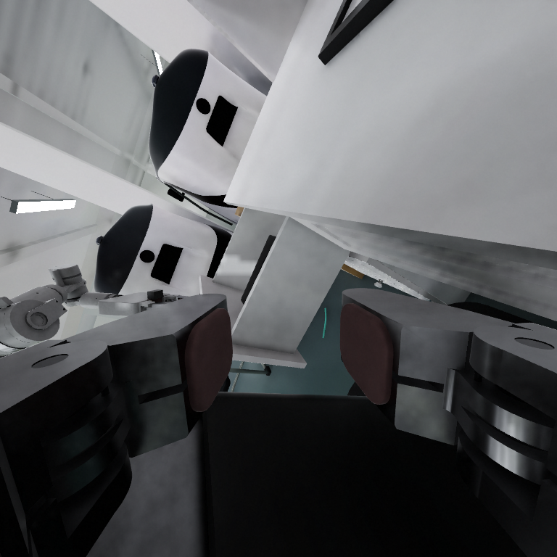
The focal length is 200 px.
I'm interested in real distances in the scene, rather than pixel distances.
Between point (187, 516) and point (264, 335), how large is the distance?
1.076 feet

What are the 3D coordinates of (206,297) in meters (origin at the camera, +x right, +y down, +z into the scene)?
(-0.033, 0.009, 0.091)

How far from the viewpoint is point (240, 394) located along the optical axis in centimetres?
15.2

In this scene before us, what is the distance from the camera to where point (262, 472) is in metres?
0.109

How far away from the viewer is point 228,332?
85mm

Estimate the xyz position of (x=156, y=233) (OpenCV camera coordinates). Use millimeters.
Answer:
(-530, -194, 855)

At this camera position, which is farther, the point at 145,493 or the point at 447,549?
the point at 447,549

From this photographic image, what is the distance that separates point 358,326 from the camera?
0.072m

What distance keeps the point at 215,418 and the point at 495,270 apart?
0.196 m

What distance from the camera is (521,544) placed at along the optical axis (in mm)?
36

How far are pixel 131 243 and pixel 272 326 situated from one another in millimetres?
765

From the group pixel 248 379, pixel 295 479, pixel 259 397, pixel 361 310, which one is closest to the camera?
pixel 361 310

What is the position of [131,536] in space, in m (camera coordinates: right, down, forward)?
(-0.057, 0.100, 0.076)

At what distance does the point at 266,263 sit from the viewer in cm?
35.8

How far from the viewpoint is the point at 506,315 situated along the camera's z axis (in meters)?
0.384

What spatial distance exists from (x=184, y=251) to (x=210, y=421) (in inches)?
36.31

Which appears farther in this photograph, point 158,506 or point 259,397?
point 259,397

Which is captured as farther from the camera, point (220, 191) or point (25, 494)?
point (220, 191)

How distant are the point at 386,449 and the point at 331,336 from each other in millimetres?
915

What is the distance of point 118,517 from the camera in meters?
0.079

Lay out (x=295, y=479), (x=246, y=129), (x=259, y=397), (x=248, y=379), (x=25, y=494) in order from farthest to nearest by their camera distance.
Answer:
1. (x=248, y=379)
2. (x=246, y=129)
3. (x=259, y=397)
4. (x=295, y=479)
5. (x=25, y=494)

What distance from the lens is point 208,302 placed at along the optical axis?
0.270ft

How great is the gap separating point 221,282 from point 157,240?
16.31 inches
